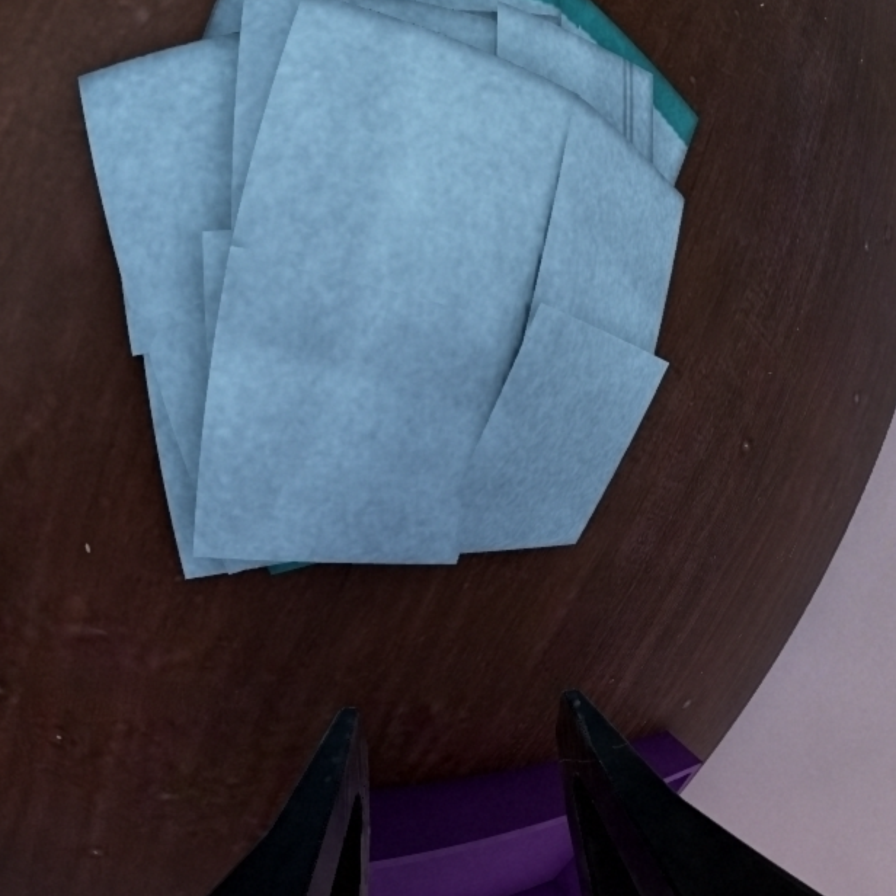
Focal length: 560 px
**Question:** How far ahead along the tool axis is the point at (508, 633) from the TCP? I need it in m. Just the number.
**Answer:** 0.119

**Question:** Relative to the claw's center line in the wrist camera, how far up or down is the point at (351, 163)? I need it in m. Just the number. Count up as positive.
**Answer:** +0.093

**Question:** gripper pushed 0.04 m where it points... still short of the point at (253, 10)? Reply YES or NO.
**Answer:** YES

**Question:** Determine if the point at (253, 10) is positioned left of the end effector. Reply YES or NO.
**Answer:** YES

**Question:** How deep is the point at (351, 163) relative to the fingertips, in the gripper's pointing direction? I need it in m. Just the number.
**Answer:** 0.076

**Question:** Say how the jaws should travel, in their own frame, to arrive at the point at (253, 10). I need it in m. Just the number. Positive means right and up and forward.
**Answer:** [-0.045, +0.135, +0.077]

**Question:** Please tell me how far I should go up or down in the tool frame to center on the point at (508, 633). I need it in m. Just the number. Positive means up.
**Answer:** -0.099

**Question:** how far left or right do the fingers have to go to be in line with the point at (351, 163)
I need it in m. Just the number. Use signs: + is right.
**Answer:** -0.022

